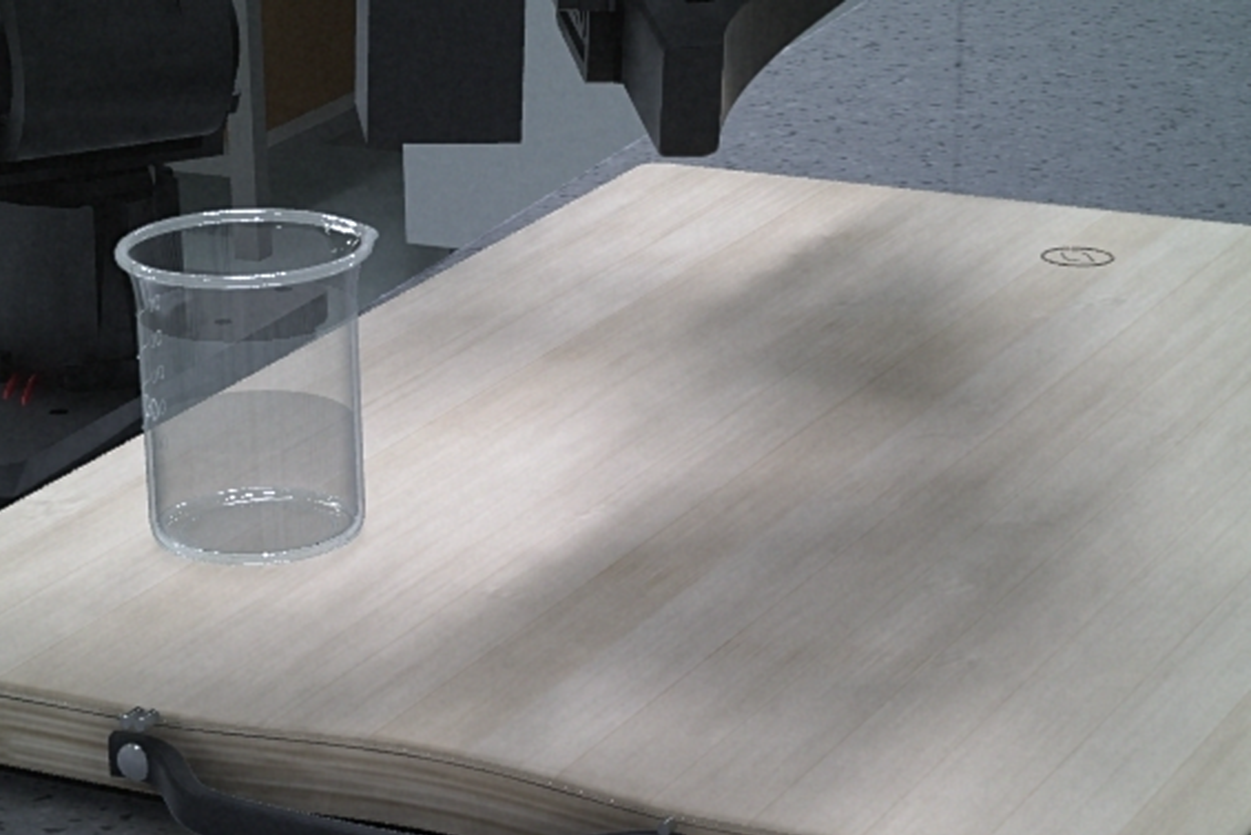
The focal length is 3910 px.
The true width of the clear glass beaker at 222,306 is 4.2cm.
